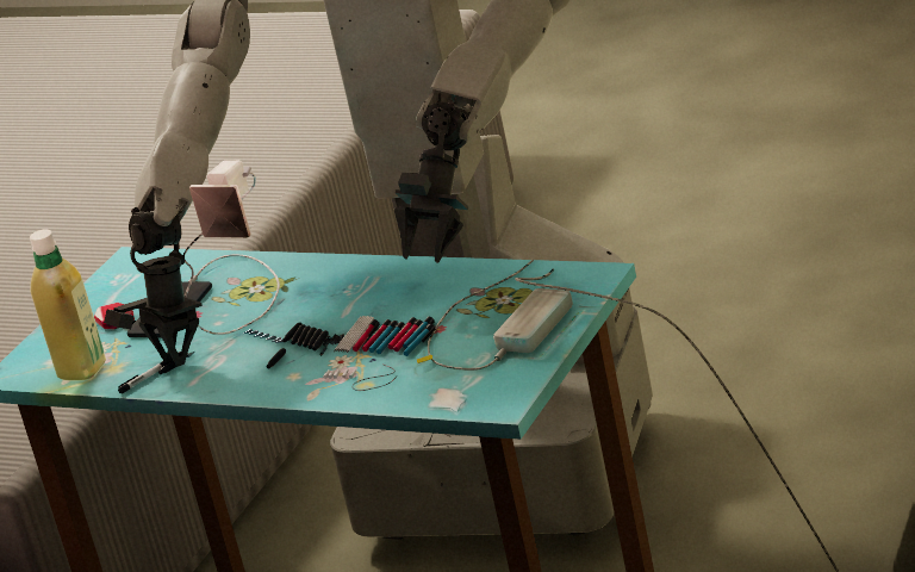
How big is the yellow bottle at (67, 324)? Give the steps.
True size ≈ 21.8 cm
Edges: (46, 254), (84, 380)
Apparent size = √((84 − 46)² + (380 − 254)²) = 132 px
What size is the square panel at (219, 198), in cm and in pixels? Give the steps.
True size ≈ 10.5 cm
Edges: (217, 165), (222, 237)
Apparent size = √((222 − 217)² + (237 − 165)²) = 72 px
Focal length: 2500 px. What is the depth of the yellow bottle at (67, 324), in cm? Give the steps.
Distance from the camera = focal length × true size / apparent size = 2500 × 21.8 / 132 = 412.9 cm
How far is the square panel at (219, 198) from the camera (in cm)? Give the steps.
Distance from the camera = focal length × true size / apparent size = 2500 × 10.5 / 72 = 364.6 cm
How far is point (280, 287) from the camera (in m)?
4.12
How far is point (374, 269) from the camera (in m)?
4.11
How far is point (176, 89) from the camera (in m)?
3.99
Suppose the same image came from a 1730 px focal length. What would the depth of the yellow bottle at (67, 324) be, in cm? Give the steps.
Distance from the camera = focal length × true size / apparent size = 1730 × 21.8 / 132 = 285.7 cm
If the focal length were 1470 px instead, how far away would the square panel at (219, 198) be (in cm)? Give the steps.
Distance from the camera = focal length × true size / apparent size = 1470 × 10.5 / 72 = 214.4 cm
